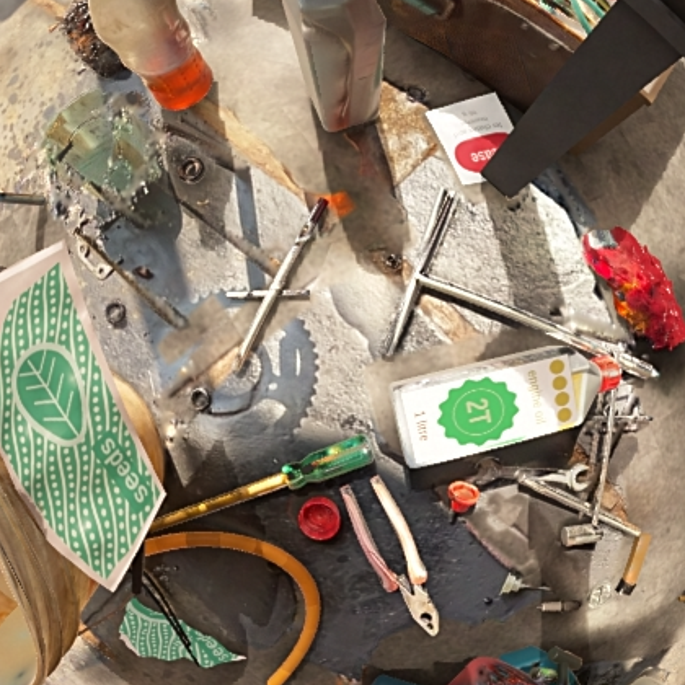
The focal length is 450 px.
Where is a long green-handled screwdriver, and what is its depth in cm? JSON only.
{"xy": [346, 452], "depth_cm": 42.5}
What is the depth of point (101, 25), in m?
0.225
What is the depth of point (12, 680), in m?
0.224
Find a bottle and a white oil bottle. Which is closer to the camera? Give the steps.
Bottle: pixel (150, 4), depth ≈ 22.5 cm
White oil bottle: pixel (501, 392), depth ≈ 38.8 cm
Depths: 22.5 < 38.8
Closer: bottle
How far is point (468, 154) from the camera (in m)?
0.400
